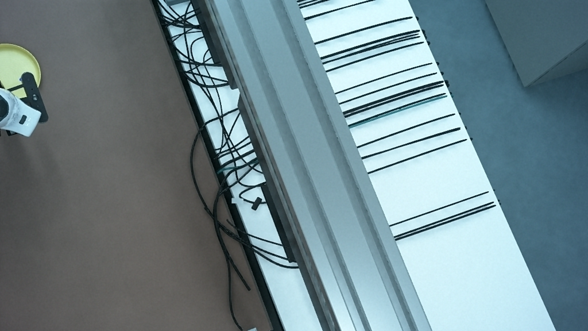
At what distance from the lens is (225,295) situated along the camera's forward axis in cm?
169.3

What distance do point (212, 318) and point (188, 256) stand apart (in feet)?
0.556

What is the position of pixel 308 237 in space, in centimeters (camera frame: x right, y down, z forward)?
(1.3, 6.5, 60.0)

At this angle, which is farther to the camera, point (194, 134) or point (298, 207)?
point (194, 134)

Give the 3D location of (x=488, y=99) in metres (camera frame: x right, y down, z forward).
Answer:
(0.815, -0.278, 2.786)

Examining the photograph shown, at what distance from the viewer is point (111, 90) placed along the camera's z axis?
5.853 ft

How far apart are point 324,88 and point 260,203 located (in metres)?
1.158

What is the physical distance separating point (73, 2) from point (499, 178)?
1.758 m

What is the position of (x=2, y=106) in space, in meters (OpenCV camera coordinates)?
(-0.591, -0.120, 1.346)

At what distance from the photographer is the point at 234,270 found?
1.713 meters

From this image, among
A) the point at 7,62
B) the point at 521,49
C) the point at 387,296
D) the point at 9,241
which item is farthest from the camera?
the point at 521,49

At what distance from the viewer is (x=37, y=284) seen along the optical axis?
163.0cm

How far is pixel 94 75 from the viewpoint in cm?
178.7

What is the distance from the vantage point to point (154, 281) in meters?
1.675

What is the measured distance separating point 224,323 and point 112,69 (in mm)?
740

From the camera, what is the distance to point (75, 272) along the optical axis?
5.416 feet

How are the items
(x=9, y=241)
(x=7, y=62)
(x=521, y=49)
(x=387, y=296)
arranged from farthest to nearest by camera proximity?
(x=521, y=49)
(x=7, y=62)
(x=9, y=241)
(x=387, y=296)

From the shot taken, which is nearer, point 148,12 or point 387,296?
point 387,296

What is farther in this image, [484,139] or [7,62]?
[484,139]

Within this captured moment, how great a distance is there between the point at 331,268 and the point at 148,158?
48.60 inches

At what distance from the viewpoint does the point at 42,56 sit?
1.779 meters

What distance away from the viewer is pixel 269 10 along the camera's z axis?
65.2 cm

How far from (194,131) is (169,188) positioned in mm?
168
